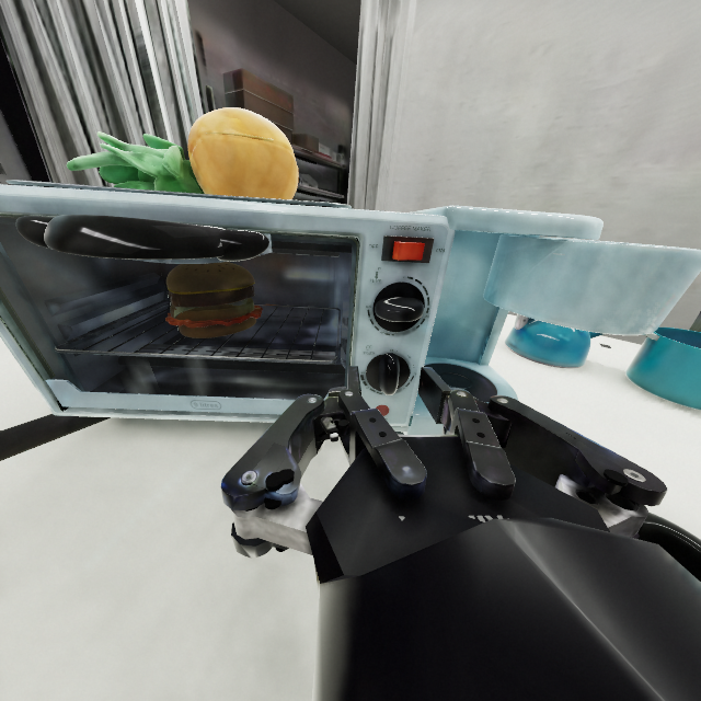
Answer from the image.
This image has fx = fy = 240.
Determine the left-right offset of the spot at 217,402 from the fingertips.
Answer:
14.0 centimetres left
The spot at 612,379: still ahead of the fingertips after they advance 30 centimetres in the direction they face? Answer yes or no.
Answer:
no
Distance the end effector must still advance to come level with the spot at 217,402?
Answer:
2.9 centimetres
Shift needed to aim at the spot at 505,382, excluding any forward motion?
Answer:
15.7 centimetres right, 5.3 centimetres down
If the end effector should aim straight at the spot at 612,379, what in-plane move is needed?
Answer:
39.7 centimetres right, 9.4 centimetres down
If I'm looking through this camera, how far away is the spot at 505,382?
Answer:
28.0 centimetres
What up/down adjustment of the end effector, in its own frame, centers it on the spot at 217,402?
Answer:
3.5 centimetres down
